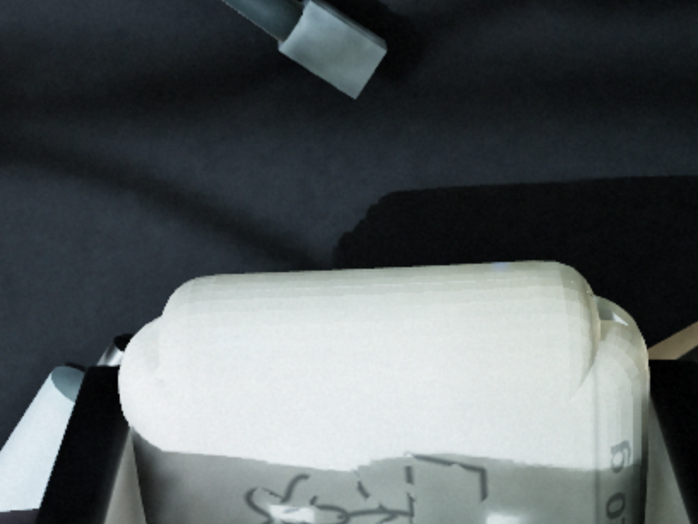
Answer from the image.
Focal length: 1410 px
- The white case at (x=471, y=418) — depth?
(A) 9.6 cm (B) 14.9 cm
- B
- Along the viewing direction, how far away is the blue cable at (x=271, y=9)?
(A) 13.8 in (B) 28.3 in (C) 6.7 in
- C
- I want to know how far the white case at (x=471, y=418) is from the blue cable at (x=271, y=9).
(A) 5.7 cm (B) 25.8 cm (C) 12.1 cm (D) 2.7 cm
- A
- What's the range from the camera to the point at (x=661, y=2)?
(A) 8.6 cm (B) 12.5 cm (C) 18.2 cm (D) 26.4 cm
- C
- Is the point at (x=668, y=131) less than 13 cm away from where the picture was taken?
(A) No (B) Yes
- A
